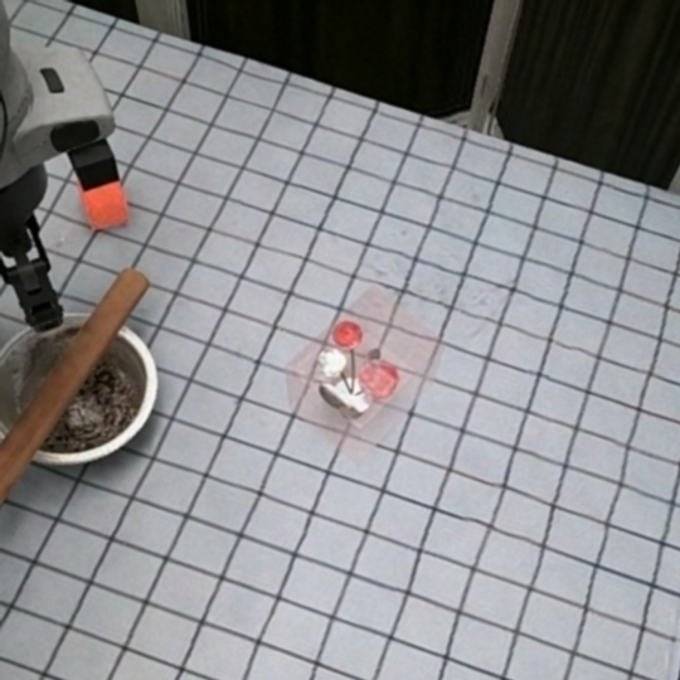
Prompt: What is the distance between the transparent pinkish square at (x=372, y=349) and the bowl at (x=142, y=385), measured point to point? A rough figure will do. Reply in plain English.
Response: Straight line: 8 inches.

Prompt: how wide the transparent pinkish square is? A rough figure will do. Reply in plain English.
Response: 5 inches

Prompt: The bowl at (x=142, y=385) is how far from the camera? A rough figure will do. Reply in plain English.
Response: Looks like 35 inches.

